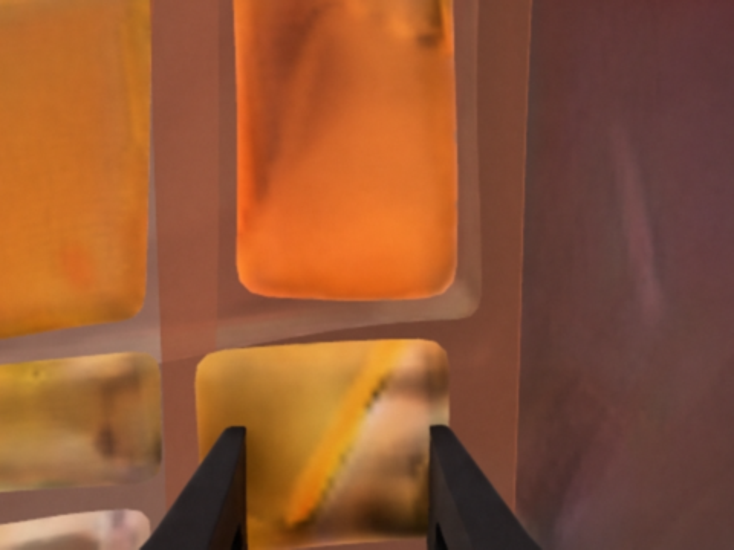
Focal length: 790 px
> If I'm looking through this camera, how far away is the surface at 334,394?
12.3 cm
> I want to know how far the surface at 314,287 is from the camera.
11.8 cm
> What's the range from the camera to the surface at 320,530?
12.5 cm
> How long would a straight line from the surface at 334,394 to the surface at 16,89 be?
7.7 cm
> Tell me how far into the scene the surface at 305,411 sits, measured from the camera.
12.3 cm
